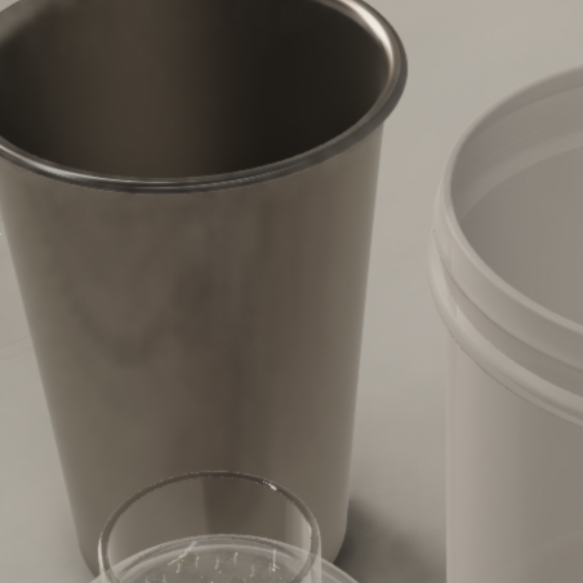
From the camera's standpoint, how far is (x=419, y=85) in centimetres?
66.1

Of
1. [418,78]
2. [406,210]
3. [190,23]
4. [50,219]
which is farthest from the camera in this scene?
[418,78]

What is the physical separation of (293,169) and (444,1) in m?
0.329

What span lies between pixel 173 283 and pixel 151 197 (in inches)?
0.82

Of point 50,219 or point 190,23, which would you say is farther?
point 190,23

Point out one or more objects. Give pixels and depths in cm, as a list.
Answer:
- silver metal cup (139, 94): 46.6 cm

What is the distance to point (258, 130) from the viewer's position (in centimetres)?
47.0

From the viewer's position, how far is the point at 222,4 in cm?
45.7

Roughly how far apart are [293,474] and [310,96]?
82 mm

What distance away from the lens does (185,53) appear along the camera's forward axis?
46.3 cm

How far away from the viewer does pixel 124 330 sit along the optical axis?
0.414 m

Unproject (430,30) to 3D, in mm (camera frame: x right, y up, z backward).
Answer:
(45, 85, -690)

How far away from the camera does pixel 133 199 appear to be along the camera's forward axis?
39.1cm

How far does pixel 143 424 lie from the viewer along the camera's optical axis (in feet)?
1.411

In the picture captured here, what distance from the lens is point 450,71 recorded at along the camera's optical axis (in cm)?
66.8

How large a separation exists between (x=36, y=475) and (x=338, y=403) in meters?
0.099

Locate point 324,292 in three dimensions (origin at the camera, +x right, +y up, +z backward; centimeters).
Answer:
(0.7, 0.0, -42.1)
